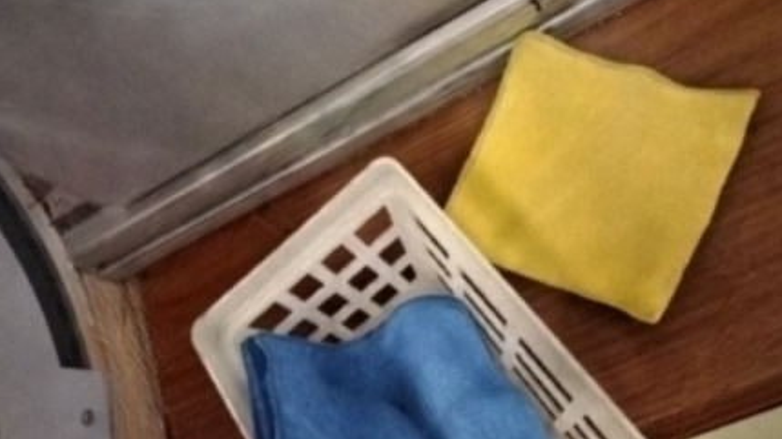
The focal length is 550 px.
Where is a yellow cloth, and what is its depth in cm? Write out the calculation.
Pixel: (595, 152)
Edge pixels: (486, 119), (712, 213)
Apparent span = √((712 − 486)² + (213 − 119)²) = 245 px
True span ≈ 9.8 cm
Depth = focal length × true span / apparent span = 550 × 9.8 / 245 = 22.0 cm
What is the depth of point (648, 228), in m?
0.211
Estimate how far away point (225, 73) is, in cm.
20.6
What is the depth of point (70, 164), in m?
0.219
